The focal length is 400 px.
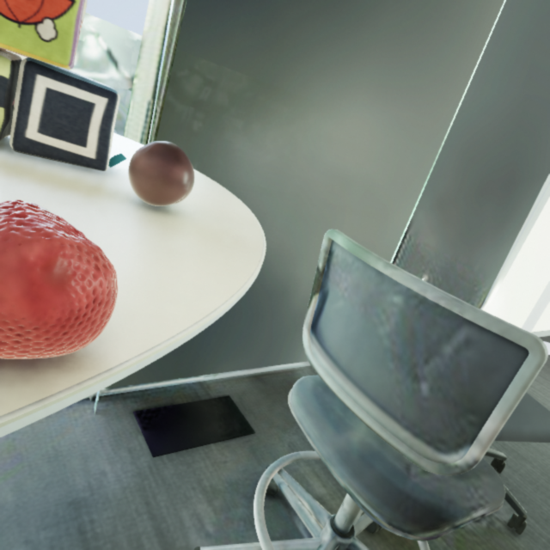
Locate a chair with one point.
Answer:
(407, 385)

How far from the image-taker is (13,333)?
105 mm

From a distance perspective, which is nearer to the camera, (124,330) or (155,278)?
(124,330)

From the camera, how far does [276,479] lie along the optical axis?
1.352 meters

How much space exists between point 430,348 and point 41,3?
62.8 cm

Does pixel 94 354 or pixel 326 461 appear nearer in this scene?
pixel 94 354

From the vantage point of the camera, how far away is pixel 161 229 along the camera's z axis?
294 mm

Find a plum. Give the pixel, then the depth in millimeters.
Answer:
(164,179), 321 millimeters

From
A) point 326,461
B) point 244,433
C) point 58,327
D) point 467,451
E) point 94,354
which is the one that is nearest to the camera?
point 58,327

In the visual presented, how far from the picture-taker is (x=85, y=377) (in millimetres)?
129

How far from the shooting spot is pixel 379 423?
2.409 ft

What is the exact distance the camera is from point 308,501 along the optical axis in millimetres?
1151

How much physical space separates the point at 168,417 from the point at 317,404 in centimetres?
84.4

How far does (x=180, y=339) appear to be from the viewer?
169 millimetres

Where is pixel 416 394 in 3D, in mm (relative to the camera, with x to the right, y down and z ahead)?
(234, 199, 669)

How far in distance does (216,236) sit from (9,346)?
0.219m

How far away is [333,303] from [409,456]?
304 millimetres

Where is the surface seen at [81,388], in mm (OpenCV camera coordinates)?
(-60, 35, 124)

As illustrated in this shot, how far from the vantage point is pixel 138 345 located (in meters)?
0.154
